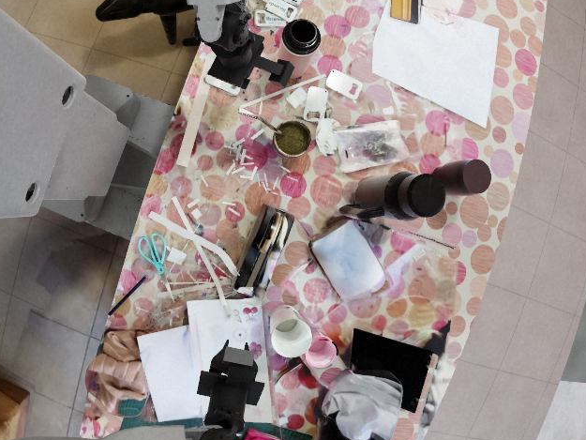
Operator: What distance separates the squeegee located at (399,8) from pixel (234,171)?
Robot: 59 centimetres
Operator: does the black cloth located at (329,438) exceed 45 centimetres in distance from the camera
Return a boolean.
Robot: true
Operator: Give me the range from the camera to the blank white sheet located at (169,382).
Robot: 94 centimetres
